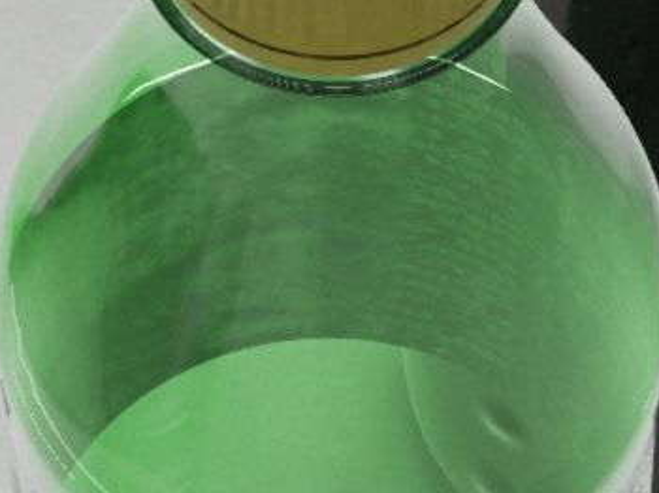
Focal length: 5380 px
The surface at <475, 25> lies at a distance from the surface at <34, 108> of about 26.5 centimeters.
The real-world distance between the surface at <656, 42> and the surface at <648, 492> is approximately 5.4 centimeters.
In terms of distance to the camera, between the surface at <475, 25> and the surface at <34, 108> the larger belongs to the surface at <34, 108>.
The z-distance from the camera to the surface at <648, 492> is 50.7 centimeters.
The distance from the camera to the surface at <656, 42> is 53.9 centimeters.
